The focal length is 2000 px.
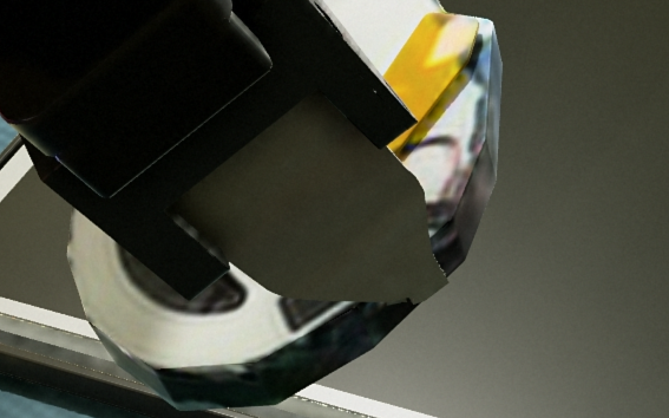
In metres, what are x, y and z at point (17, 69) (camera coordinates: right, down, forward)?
(-0.033, -0.015, 0.212)

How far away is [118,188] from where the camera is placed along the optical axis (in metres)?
0.217

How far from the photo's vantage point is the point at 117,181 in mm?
217

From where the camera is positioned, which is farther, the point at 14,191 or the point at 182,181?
the point at 14,191

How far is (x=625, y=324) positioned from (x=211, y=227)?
0.557 feet

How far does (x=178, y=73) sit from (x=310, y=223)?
5.2 cm

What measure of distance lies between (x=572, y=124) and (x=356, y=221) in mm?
194

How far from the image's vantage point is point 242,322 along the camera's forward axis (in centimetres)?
31.0

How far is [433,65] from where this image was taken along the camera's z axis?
1.037 feet

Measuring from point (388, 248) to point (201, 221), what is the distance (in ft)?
0.130

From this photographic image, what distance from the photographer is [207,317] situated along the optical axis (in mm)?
314

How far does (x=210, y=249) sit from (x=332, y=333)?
6.2 cm

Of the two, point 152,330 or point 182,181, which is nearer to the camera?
point 182,181

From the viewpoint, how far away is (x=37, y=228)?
43.8 centimetres

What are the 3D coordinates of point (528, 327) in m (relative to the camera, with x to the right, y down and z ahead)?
(0.039, 0.024, 0.401)

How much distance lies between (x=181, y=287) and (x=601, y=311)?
17.3 cm

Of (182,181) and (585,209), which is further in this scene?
(585,209)

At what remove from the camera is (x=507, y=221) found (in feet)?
1.401

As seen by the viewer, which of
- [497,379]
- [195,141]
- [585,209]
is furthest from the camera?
[585,209]

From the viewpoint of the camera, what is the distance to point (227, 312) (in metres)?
0.313

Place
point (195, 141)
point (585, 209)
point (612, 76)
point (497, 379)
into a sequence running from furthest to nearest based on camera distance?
point (612, 76) > point (585, 209) > point (497, 379) > point (195, 141)

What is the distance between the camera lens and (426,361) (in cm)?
39.6

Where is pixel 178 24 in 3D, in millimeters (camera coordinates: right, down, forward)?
(-16, -19, 206)
